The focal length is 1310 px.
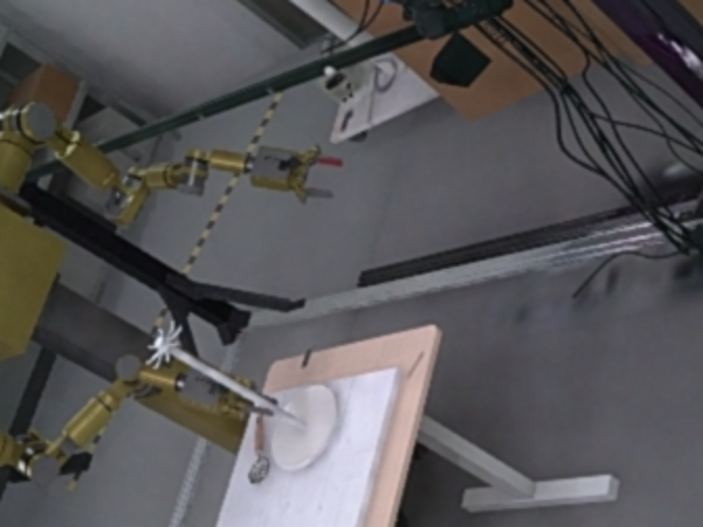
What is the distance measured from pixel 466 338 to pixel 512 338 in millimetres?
187

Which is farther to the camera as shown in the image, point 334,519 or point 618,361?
point 618,361

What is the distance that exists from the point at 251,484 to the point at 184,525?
1439 millimetres

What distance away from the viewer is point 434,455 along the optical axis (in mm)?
3596

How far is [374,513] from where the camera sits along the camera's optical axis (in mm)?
2669

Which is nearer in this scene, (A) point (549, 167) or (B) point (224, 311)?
(A) point (549, 167)

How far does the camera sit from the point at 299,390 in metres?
3.070

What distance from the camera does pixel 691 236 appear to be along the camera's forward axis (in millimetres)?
3110

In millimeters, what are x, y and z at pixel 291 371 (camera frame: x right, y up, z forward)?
(-148, -265, 3179)

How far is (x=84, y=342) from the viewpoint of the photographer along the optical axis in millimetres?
3096

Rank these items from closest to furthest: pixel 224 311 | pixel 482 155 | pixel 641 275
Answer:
1. pixel 641 275
2. pixel 482 155
3. pixel 224 311

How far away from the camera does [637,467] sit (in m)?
3.042

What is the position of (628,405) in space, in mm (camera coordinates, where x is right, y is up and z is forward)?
(662, -340, 3160)

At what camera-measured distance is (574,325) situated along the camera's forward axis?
344.3 cm

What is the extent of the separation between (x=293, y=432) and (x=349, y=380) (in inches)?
7.09

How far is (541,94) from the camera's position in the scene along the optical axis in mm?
4089

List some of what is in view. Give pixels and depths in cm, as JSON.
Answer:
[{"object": "white stand", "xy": [297, 423], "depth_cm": 293.1}]

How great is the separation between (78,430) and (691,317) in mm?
1466
